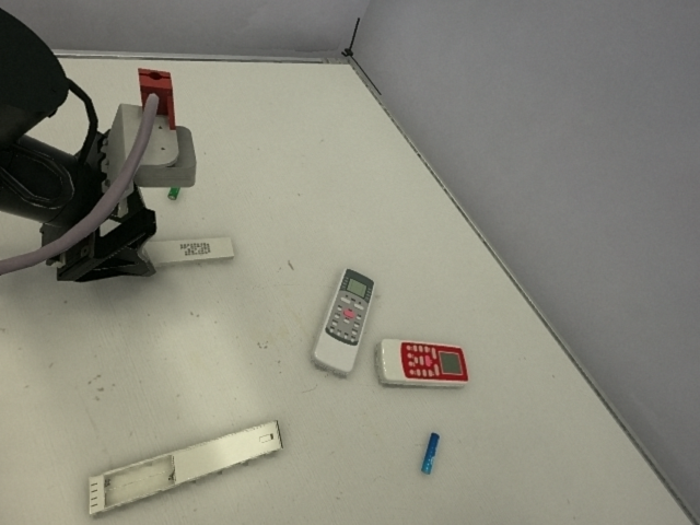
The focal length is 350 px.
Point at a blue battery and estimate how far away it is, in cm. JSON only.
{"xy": [430, 454], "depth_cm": 39.5}
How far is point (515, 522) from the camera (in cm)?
40.5
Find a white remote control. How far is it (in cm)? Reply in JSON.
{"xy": [426, 364], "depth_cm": 43.8}
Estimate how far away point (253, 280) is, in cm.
42.5
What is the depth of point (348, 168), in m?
0.592
